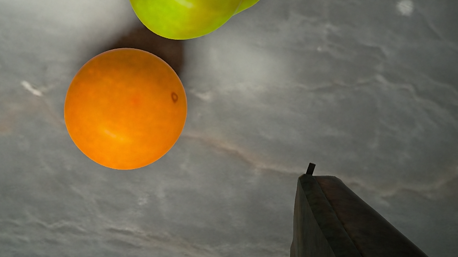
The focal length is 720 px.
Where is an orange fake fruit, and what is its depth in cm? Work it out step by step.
Position in the image: (111, 111)
Edges: (81, 151), (168, 65)
Size in the image = sqrt((168 - 81)**2 + (151 - 65)**2) = 122 px
Physical size ~ 3.2 cm
Depth = focal length * physical size / size in the image = 720 * 3.2 / 122 = 18.9 cm
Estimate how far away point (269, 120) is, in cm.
21.3
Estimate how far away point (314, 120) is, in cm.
21.2
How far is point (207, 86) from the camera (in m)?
0.207
